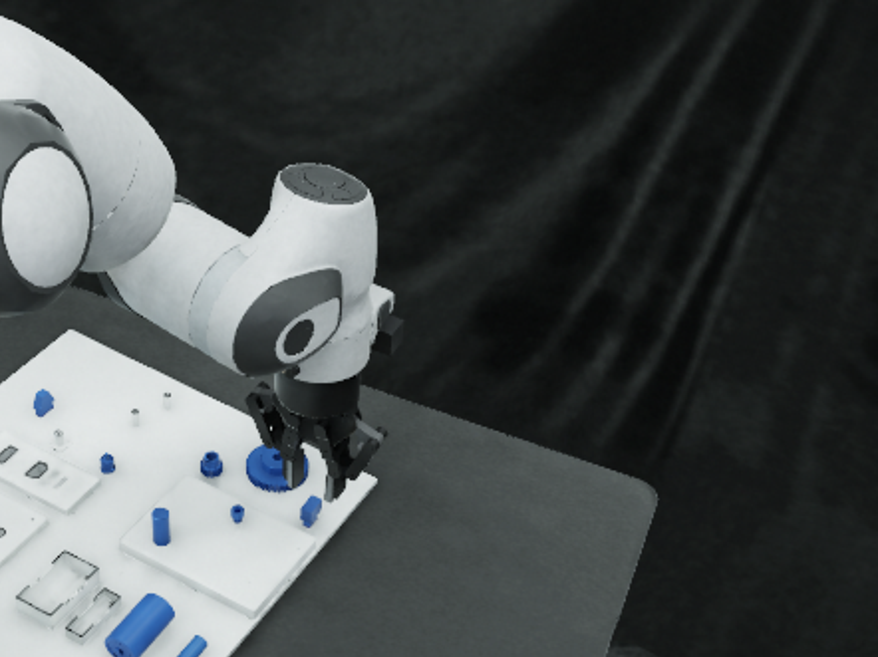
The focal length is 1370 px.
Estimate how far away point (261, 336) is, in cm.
102.5
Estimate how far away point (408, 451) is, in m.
1.455
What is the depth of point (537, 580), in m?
1.366
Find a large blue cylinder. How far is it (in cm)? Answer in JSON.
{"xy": [124, 642], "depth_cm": 118.4}
